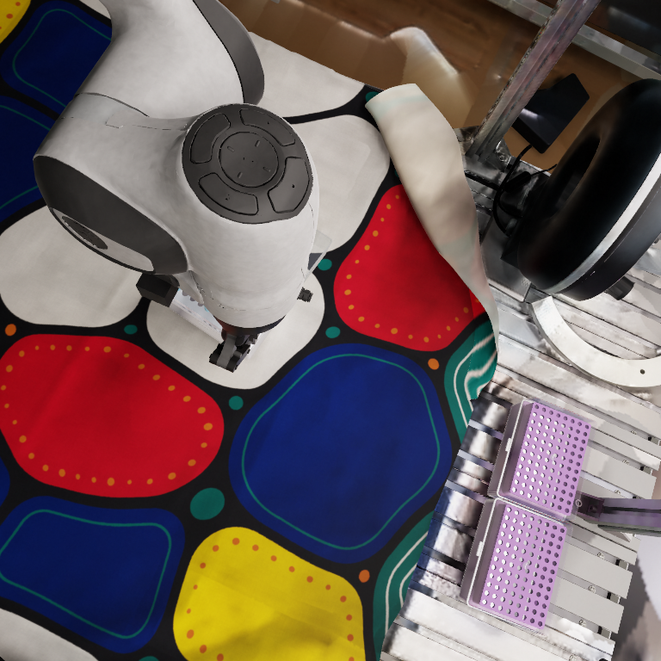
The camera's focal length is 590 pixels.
1. Going by depth from the camera, is the surface at (455, 215) the nearer one relative to the black slab near (546, 109)?
yes
2. Which of the purple pipette tip box near (515, 533) and the surface at (639, 390) is the camera farther from?
surface at (639, 390)
3. Q: distance between the black slab near (546, 109) and the surface at (455, 215)? Give it in metres. Just the number.
1.169
4. am i right that the surface at (58, 426) is further from camera than the surface at (569, 2)
yes
5. Tell which is farther away: the surface at (45, 176) or the surface at (251, 555).
surface at (251, 555)
6. depth of the surface at (256, 634)
Give it in metres. Just the number.
0.633
7. How distant is the purple pipette tip box near (515, 533) from the surface at (256, 634)? Give it in metres. Just the number.
0.298
